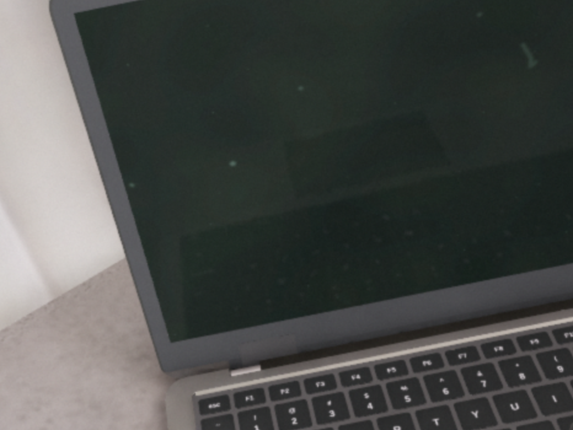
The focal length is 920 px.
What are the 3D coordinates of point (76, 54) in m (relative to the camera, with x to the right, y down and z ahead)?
(-0.078, -0.060, 0.340)

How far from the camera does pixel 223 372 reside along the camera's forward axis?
447 millimetres

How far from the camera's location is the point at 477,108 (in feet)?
1.26

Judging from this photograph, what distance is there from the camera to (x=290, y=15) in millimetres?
344

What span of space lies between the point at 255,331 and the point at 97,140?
0.427 ft

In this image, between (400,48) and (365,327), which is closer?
(400,48)

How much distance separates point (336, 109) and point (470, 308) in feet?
0.46

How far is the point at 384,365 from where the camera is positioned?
441mm

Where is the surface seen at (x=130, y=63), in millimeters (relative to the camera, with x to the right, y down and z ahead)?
(-59, -57, 346)

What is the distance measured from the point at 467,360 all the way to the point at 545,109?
124 mm

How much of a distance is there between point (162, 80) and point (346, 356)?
0.17 meters

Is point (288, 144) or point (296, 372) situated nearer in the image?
point (288, 144)

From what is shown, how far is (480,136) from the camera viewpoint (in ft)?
1.29

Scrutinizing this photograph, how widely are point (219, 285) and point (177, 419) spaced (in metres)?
0.07

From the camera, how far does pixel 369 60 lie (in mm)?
361

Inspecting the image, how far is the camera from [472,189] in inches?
16.11

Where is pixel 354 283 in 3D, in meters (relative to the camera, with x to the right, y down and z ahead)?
(0.032, 0.032, 0.432)

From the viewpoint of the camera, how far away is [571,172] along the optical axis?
412 mm

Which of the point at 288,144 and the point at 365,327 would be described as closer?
the point at 288,144

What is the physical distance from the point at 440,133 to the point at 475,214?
5.0 cm

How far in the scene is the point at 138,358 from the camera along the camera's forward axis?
476 mm
